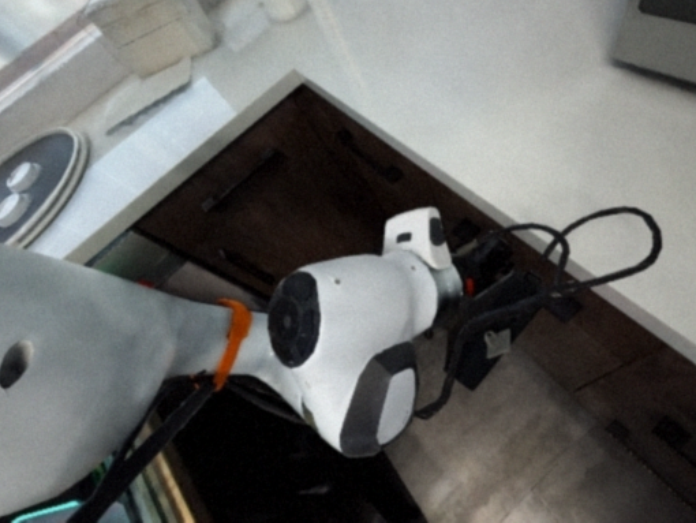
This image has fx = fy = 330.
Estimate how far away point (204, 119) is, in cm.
76.0
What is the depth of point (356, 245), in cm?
129.2
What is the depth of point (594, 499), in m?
0.914
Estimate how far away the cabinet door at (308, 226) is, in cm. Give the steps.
Physical size: about 45.4 cm
Endpoints: (244, 282), (353, 189)
Apparent size = sqrt((353 - 244)^2 + (282 - 189)^2) = 143 px
Depth = focal length * physical size / apparent size = 330 * 45.4 / 143 = 104.8 cm
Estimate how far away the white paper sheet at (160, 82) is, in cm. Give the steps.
Physical size: about 28.4 cm
Endpoints: (106, 117), (191, 64)
Apparent size = sqrt((191 - 106)^2 + (117 - 64)^2) = 100 px
Depth = focal length * physical size / apparent size = 330 * 28.4 / 100 = 93.7 cm
